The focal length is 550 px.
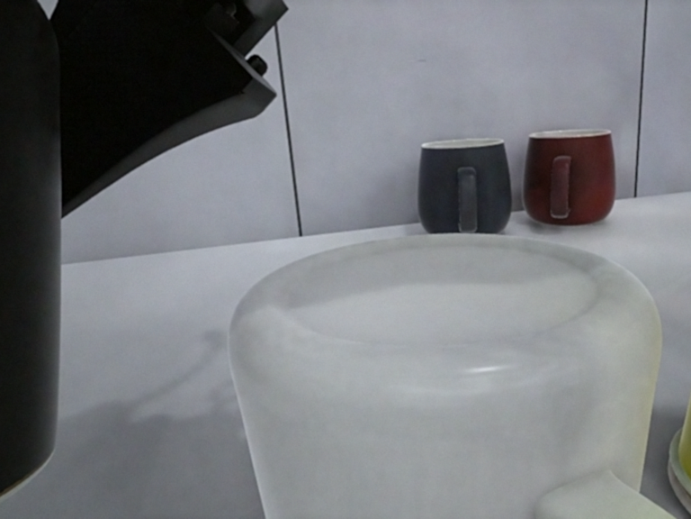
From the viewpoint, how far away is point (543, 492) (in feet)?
0.282

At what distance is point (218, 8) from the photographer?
0.434 ft

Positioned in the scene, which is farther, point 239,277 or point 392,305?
point 239,277

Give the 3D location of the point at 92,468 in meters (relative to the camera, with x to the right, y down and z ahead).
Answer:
(-0.100, 0.082, 0.224)

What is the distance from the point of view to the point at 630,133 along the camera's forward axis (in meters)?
0.617

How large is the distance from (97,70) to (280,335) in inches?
3.29

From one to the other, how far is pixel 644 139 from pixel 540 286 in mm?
611

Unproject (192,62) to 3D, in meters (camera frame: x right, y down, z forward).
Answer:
(-0.035, -0.046, 0.130)

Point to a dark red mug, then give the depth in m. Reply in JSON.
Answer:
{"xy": [580, 185], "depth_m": 0.504}

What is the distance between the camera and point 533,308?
0.343ft

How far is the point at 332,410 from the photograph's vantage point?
0.285ft

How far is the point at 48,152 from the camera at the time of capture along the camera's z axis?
10.5 cm

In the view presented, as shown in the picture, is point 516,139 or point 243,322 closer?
point 243,322

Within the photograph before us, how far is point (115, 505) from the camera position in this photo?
20.1cm

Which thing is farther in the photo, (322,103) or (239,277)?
(322,103)

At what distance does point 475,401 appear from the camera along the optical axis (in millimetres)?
80

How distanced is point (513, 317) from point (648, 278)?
12.68 inches

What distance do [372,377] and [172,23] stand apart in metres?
0.097

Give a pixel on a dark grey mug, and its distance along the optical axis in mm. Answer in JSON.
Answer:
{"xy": [478, 195], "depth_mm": 485}
